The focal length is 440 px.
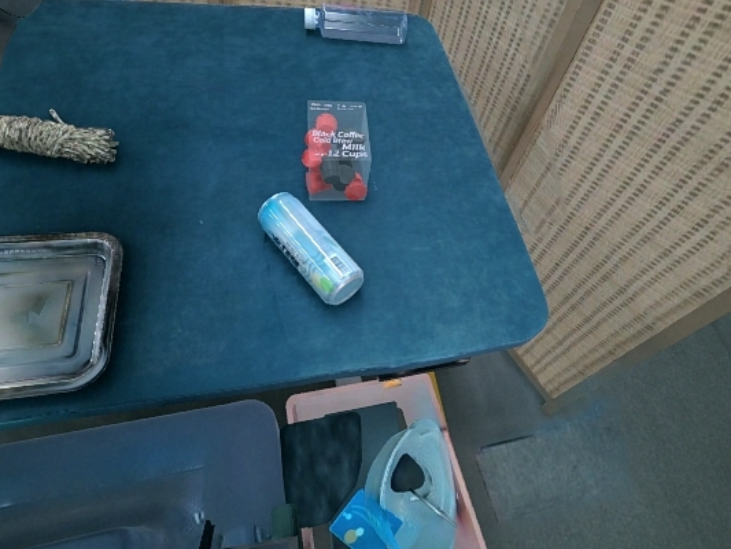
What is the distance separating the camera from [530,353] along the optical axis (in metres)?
1.203

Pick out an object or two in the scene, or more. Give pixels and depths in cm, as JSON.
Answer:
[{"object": "drink can", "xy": [333, 282], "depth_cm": 48.8}, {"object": "clear plastic bottle", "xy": [368, 21], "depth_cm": 76.3}]

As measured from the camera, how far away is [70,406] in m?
0.448

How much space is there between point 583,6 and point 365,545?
3.133 ft

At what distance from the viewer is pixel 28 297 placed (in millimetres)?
498

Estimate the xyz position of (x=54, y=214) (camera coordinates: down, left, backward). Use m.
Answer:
(-0.072, 0.376, -0.553)

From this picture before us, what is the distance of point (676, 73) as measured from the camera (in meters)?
0.605

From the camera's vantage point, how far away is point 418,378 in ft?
2.959

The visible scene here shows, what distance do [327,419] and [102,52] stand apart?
0.717m

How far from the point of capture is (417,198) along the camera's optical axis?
2.070 ft

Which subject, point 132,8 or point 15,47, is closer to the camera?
point 15,47

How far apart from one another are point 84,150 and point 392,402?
2.493 ft

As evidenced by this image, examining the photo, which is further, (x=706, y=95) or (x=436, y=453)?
(x=436, y=453)

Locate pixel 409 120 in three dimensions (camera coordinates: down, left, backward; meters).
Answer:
(-0.252, -0.073, -0.711)

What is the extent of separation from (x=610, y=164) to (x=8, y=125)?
890 mm

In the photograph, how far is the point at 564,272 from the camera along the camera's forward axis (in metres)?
0.959

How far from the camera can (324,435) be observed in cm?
82.2

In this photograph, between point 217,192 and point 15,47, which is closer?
point 217,192
